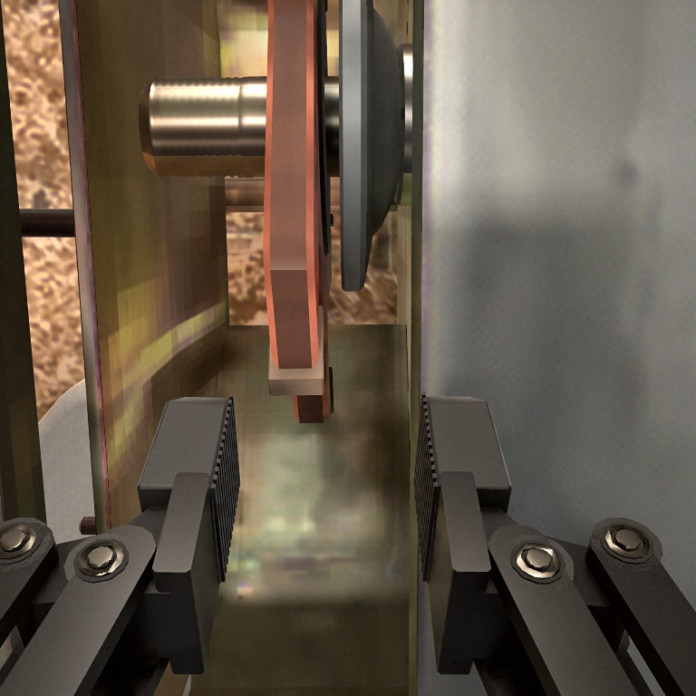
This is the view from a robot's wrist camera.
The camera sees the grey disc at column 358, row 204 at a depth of 6.6 inches.
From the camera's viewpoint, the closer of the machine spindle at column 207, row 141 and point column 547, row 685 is point column 547, row 685.
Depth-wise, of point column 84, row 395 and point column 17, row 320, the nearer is point column 17, row 320.
